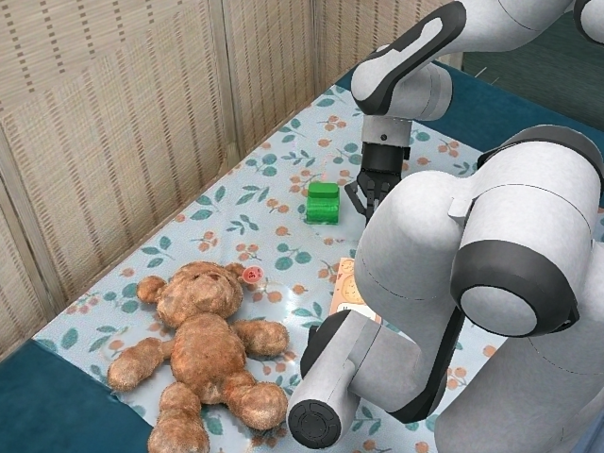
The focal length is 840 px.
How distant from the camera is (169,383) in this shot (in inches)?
57.12

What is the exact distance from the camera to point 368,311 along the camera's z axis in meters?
1.482

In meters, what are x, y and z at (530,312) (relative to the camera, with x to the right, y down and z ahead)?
(0.192, 0.072, 0.703)

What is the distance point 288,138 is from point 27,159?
55.7 cm

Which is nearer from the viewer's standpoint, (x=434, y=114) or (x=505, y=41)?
(x=505, y=41)

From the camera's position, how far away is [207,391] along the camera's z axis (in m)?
1.380

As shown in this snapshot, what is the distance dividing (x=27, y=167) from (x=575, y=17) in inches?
45.49

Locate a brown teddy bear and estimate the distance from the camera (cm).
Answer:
(209,378), 138.1 cm

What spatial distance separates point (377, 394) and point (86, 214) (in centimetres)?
108.2

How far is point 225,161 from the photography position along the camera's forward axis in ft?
6.876

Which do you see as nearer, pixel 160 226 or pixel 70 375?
pixel 70 375

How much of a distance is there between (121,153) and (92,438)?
71.6 centimetres

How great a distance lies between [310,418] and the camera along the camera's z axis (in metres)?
1.045

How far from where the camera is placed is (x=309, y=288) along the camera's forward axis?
158.2 centimetres

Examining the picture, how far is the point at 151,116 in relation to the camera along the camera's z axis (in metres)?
1.866

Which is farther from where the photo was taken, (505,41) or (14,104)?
(14,104)

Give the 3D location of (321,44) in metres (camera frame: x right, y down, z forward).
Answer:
(0.057, -0.536, 2.472)

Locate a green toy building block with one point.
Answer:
[327, 198]

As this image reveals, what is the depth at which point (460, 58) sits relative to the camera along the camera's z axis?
2154 millimetres
